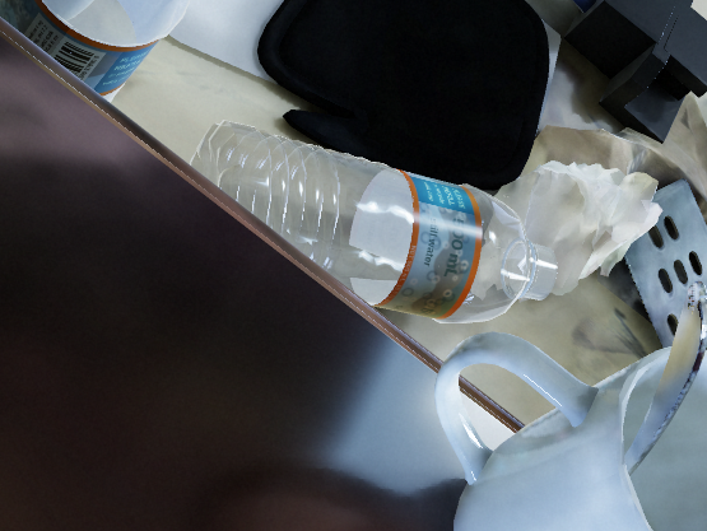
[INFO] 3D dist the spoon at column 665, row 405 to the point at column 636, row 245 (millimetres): 455
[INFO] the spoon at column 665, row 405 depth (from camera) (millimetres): 404
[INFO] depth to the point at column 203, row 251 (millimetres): 513
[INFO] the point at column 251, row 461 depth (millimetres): 488
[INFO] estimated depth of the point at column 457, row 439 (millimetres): 496
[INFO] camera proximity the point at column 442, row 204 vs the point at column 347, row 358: point at column 347, row 358
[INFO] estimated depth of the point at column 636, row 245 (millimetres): 849
